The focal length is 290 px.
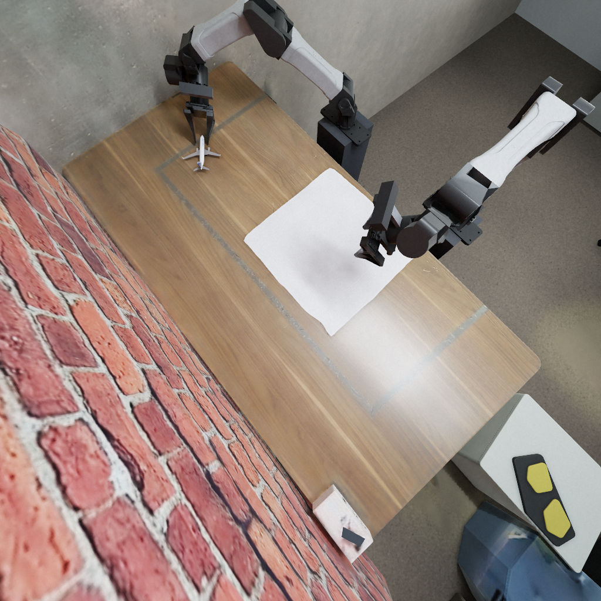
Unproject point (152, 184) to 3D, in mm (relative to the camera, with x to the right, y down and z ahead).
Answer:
(-499, -390, 970)

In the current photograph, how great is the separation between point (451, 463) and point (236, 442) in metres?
1.426

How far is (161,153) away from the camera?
0.999 m

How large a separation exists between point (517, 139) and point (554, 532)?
1.425 meters

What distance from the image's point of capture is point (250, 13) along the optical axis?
0.688 meters

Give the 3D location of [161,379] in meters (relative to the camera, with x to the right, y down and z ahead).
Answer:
(-0.251, 0.142, 0.520)

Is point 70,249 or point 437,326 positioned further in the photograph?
point 437,326

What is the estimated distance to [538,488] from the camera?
1.122 m

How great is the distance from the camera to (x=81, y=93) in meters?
0.882

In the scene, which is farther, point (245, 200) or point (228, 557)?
point (245, 200)

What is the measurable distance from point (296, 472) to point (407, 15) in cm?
221.6

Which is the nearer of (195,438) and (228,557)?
(228,557)

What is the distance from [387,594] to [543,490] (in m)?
0.784

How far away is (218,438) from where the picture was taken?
56.1 centimetres

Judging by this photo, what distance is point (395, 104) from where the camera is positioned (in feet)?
6.924

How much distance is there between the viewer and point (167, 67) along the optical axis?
85.5cm

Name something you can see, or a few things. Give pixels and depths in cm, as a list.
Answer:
- white box (499, 446): 118.0 cm

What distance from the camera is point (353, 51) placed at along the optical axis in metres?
1.489
